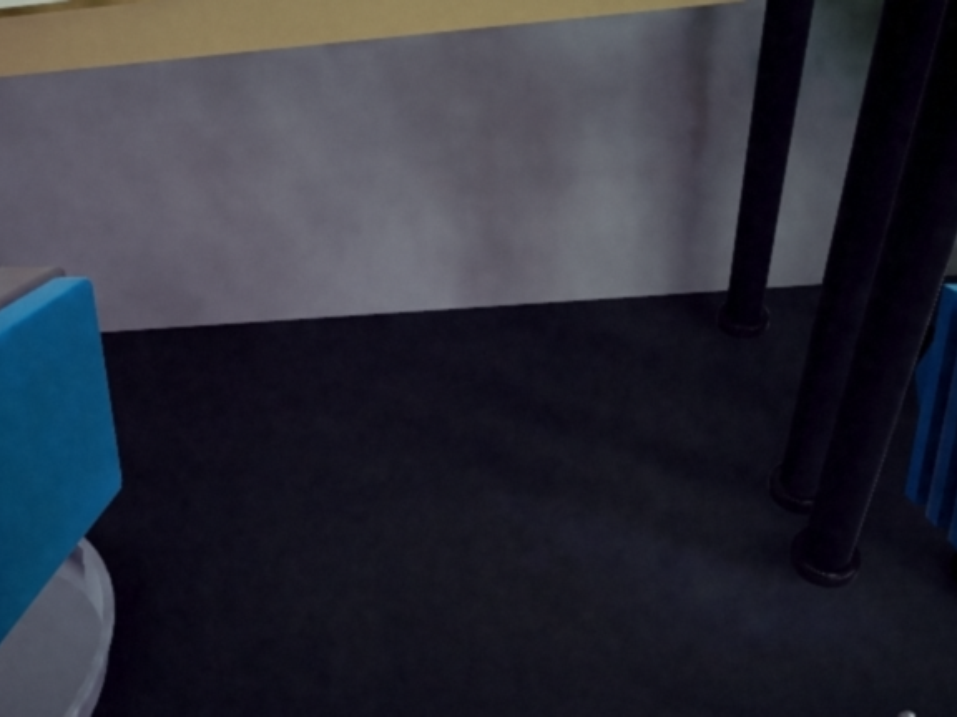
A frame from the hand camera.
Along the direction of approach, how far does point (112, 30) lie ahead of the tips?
Close to 17.8 centimeters.
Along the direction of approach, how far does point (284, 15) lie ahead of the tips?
Close to 17.7 centimeters.
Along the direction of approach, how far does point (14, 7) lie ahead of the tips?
Close to 17.3 centimeters.
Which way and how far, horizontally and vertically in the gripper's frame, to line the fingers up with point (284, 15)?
Move 5.4 centimeters to the left and 3.5 centimeters up.
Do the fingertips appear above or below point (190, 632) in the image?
The fingertips appear above point (190, 632) in the image.
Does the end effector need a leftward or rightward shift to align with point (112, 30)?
Left, that's it.
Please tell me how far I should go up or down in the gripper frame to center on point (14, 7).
Go 3.7 centimeters up.
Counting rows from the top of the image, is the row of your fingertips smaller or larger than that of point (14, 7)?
The row number is larger for the fingertips.
